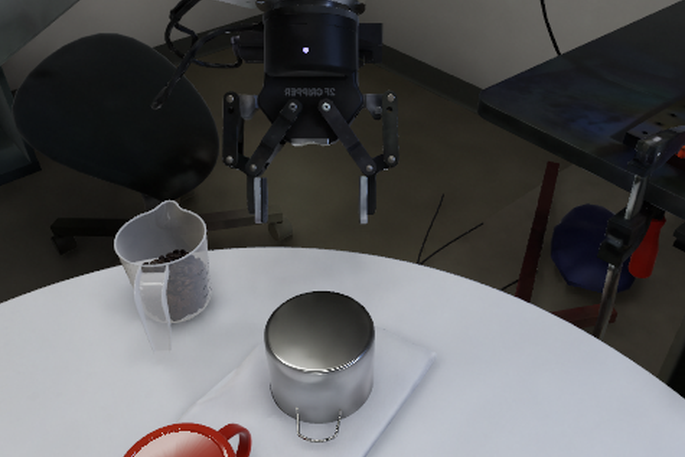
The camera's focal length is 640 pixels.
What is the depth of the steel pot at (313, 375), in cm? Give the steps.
Actual size ≈ 8.6 cm
Edge pixels: (268, 366), (374, 366)
Size in the image = 374 − 268 = 106 px
Depth = focal length × actual size ÷ size in the image = 640 × 8.6 ÷ 106 = 51.9 cm
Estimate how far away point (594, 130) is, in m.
0.628
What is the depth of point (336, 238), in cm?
184.9
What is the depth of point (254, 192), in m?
0.512
